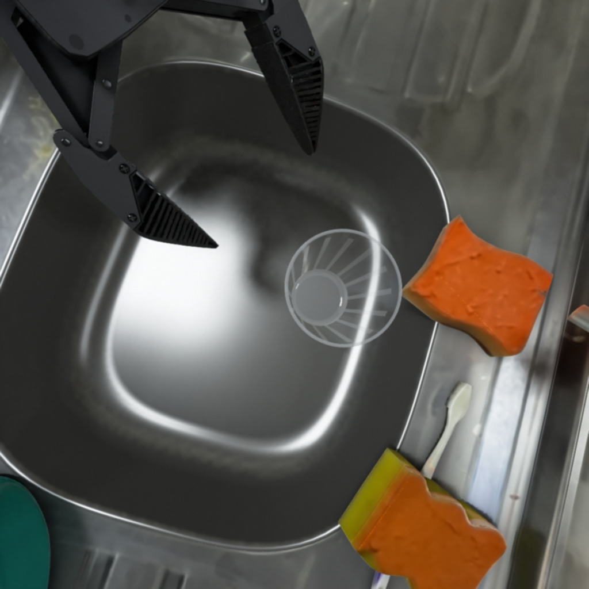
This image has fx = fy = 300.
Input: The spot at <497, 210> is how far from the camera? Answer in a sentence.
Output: Seen from the camera, the spot at <497, 210> lies at a depth of 0.264 m.
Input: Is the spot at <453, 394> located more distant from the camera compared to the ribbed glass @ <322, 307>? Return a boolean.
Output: False
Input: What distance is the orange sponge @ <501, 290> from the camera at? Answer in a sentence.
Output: Along the camera's viewing axis, the orange sponge @ <501, 290> is 0.232 m out.
